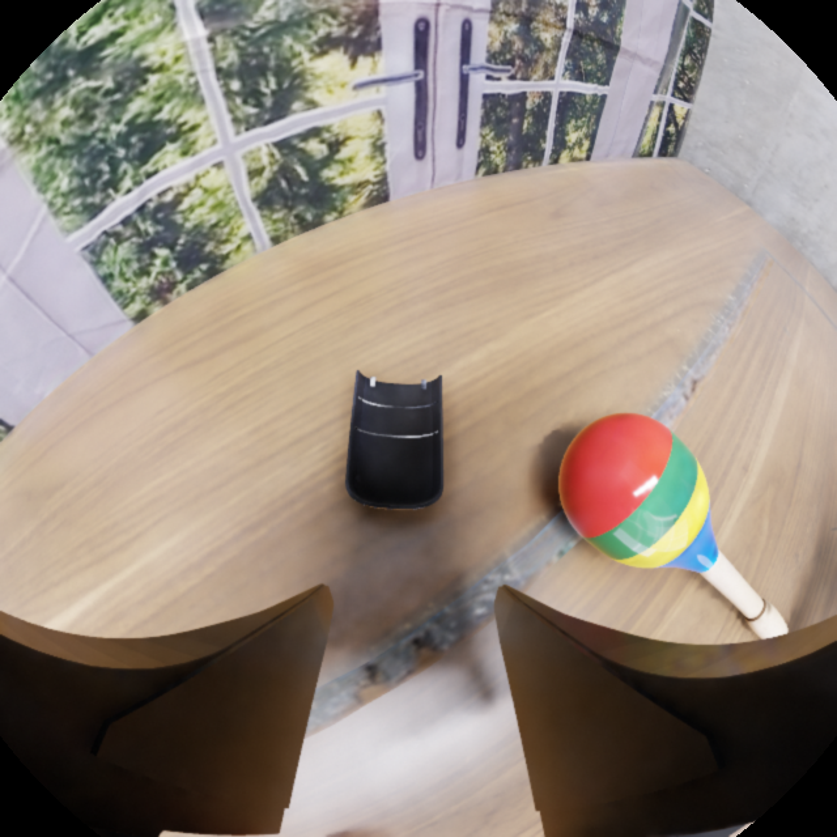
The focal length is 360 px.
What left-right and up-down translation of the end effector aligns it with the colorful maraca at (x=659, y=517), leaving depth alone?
right: 84 mm, then up: 21 mm
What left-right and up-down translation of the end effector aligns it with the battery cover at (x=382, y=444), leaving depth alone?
left: 15 mm, then up: 10 mm
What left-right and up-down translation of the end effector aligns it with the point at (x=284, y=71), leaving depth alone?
left: 81 mm, then up: 222 mm
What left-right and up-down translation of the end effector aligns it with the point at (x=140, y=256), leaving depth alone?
left: 186 mm, then up: 111 mm
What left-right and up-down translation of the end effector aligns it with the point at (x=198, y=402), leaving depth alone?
left: 122 mm, then up: 23 mm
